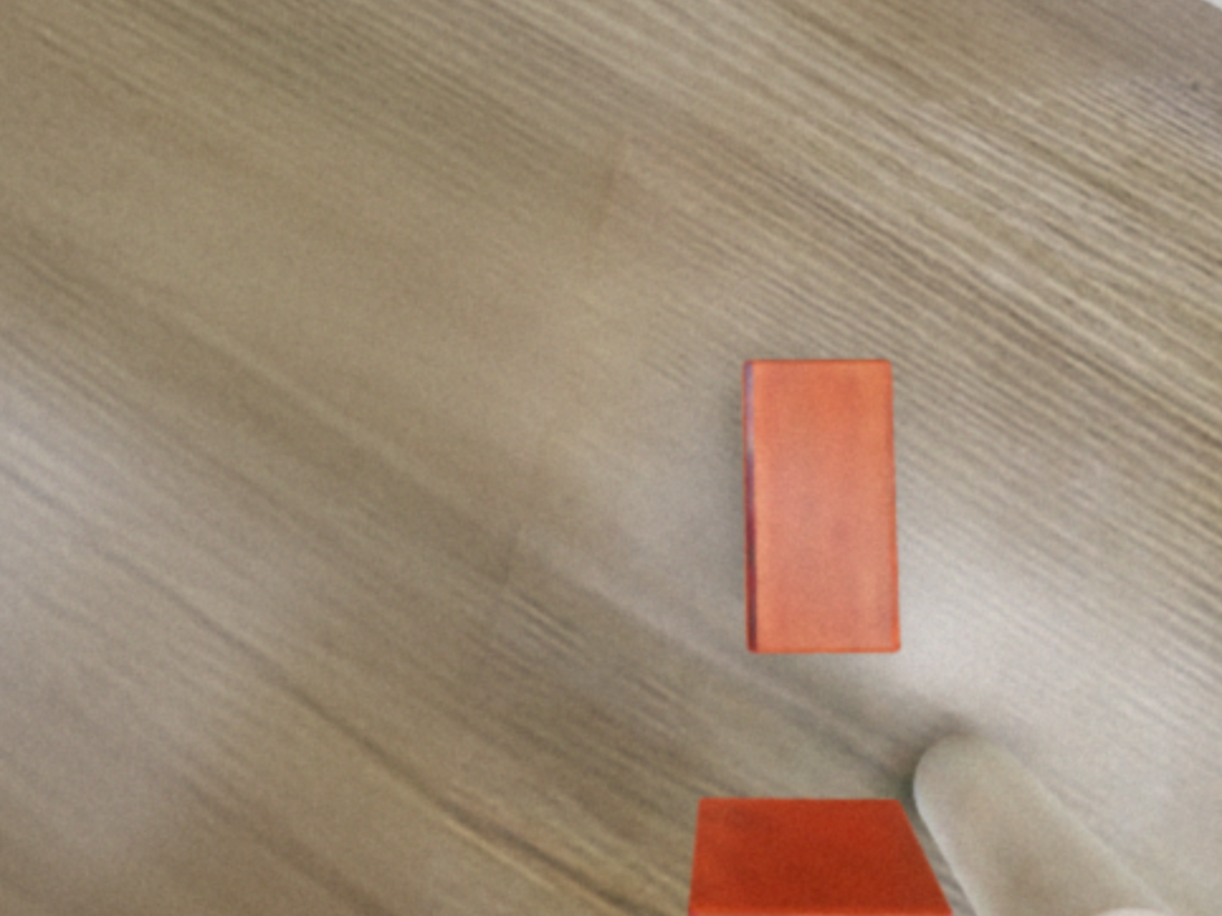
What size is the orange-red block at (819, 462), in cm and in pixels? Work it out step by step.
True size ≈ 5.9 cm
Edges: (818, 359), (822, 652)
Apparent size = √((822 - 818)² + (652 - 359)²) = 293 px
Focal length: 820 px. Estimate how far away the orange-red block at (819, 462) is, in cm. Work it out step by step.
Depth = focal length · true size / apparent size = 820 · 5.9 / 293 = 16.5 cm
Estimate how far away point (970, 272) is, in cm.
22.9
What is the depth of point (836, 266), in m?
0.23
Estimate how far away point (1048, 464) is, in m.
0.22
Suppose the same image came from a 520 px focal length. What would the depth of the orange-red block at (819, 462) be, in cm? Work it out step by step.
Depth = focal length · true size / apparent size = 520 · 5.9 / 293 = 10.5 cm
